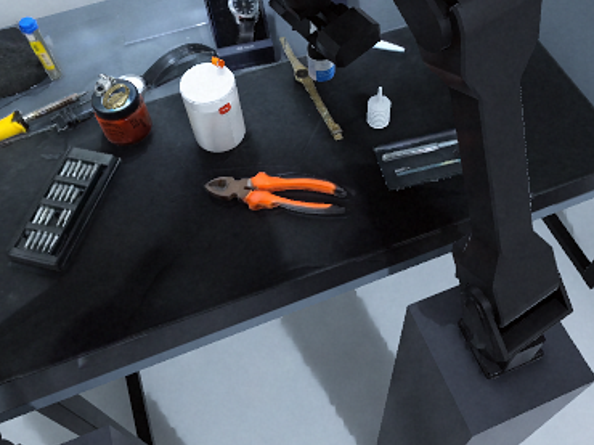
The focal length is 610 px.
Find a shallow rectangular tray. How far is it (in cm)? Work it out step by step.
Location: (435, 158)
Edges: (380, 169), (452, 152)
Apparent size = √((452 − 380)² + (169 − 152)²) = 74 px
Actual size ≈ 9.3 cm
Depth = focal length × actual size ÷ apparent size = 610 × 9.3 ÷ 74 = 76.7 cm
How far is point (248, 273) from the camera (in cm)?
67.3
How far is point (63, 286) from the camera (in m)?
0.67
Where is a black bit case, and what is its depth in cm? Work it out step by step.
Location: (81, 180)
Edges: (34, 265), (95, 151)
Apparent size = √((95 − 34)² + (265 − 151)²) = 129 px
Actual size ≈ 15.6 cm
Depth = focal length × actual size ÷ apparent size = 610 × 15.6 ÷ 129 = 73.8 cm
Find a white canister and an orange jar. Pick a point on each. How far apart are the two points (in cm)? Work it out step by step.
White canister: pixel (219, 121), depth ≈ 72.1 cm
Orange jar: pixel (124, 130), depth ≈ 75.2 cm
Gap across the image ≈ 12.3 cm
Depth gap = 75.2 − 72.1 = 3.1 cm
Total distance = √(gap across the image² + depth gap²) = √(12.3² + 3.1²) = 12.7 cm
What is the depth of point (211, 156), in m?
0.77
